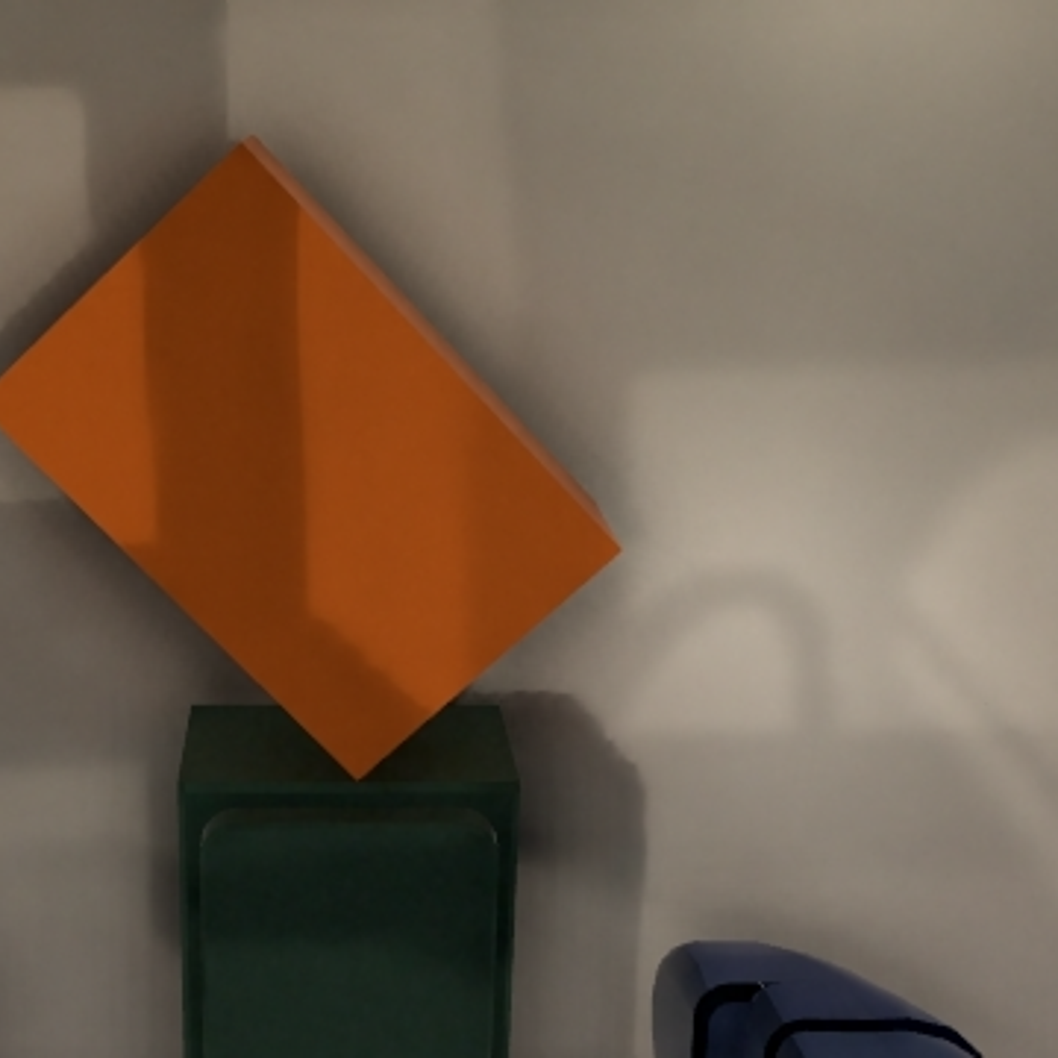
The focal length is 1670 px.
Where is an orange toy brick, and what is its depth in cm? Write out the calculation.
Pixel: (383, 518)
Opposite edges: (113, 267), (496, 658)
Apparent span = √((496 - 113)² + (658 - 267)²) = 547 px
Physical span ≈ 2.4 cm
Depth = focal length × physical span / apparent span = 1670 × 2.4 / 547 = 7.3 cm
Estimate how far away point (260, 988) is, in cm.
7.8
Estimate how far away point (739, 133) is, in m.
0.078
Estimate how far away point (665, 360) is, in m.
0.081
